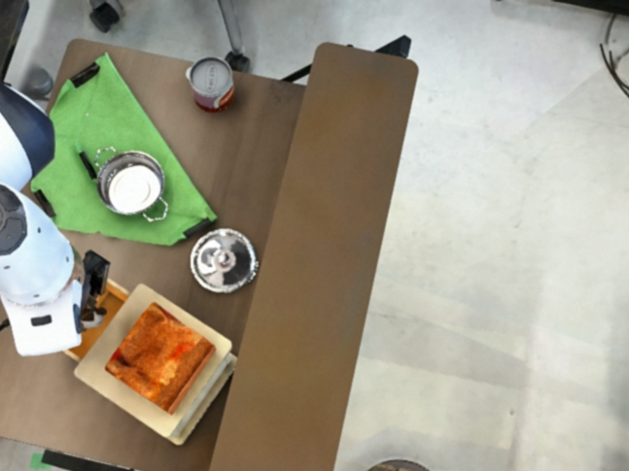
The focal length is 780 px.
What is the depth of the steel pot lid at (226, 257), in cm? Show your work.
Physical size ≈ 9.8 cm
Edges: (200, 284), (247, 237)
Size in pixels = √((247 − 200)² + (284 − 237)²) = 66 px
Distance from the camera = focal length × physical size ÷ size in pixels = 780 × 9.8 ÷ 66 = 115.8 cm
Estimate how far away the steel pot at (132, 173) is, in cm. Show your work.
Physical size ≈ 9.9 cm
Edges: (97, 178), (163, 189)
Size in pixels = √((163 − 97)² + (189 − 178)²) = 67 px
Distance from the camera = focal length × physical size ÷ size in pixels = 780 × 9.9 ÷ 67 = 115.3 cm
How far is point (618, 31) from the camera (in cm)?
204.0
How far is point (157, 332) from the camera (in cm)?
94.6
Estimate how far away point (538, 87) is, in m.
2.002
